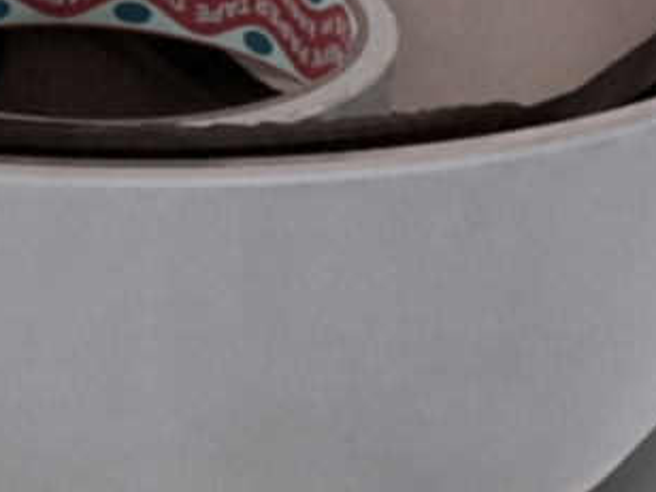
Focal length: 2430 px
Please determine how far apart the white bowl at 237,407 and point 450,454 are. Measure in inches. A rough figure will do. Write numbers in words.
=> One inch
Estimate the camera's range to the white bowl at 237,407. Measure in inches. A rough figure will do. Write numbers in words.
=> Nine inches
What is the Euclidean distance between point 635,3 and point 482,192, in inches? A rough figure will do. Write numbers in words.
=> Five inches
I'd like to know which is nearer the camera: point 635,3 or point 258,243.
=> Point 258,243
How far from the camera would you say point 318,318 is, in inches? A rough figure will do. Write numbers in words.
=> Nine inches
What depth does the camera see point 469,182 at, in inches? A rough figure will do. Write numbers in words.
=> Nine inches
